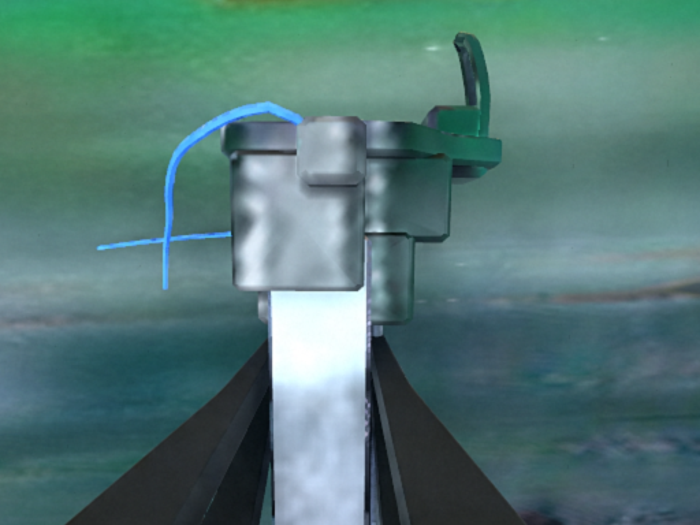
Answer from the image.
Is the spot at pixel (279, 84) in excess of 40 cm from the lens? -> no
Let me know the depth of the blue wire at (172, 166). -> 8.0 cm
Looking at this photo, is the mechanical assembly at (332, 272) farther from the camera than the spot at pixel (171, 316)? -> no
Would the spot at pixel (349, 386) be farther from the viewpoint than the spot at pixel (95, 390)? -> no
How far does the spot at pixel (15, 231) lie from the point of view of this shot? -> 17.1 cm
what is distance of the spot at pixel (516, 353) to the camera -> 18.2 cm
Report the point-to-point distance between the blue wire at (172, 166) and the mechanical assembly at (332, 272). -> 5.1 cm
How far would I have to move to get from the spot at pixel (279, 84) to the spot at pixel (349, 386) in a straight line? -> 15.7 cm
